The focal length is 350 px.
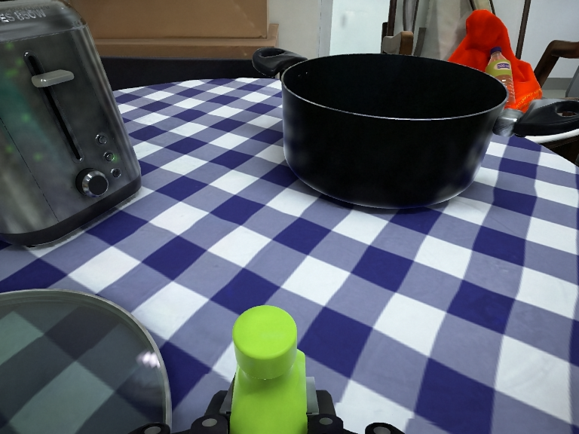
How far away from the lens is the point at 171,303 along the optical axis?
0.911 ft

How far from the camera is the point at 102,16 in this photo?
0.957 meters

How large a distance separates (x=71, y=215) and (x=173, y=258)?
4.19 inches

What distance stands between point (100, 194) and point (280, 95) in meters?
0.430

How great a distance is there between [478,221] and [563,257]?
0.076 m

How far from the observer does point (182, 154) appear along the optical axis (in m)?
0.478

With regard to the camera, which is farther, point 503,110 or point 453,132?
point 503,110

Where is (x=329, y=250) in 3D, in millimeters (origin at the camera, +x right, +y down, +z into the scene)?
(36, 31, 326)

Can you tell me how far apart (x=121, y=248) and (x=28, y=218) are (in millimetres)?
78

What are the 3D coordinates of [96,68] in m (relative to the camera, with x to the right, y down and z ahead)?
(-0.177, -0.136, 0.325)

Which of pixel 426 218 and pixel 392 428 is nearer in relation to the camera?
pixel 392 428

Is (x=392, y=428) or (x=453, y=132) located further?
(x=453, y=132)

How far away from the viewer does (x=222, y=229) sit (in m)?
0.351

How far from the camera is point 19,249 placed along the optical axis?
328 mm

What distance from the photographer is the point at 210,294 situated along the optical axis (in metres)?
0.285

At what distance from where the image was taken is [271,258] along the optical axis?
0.318m

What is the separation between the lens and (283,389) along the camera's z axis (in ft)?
0.416
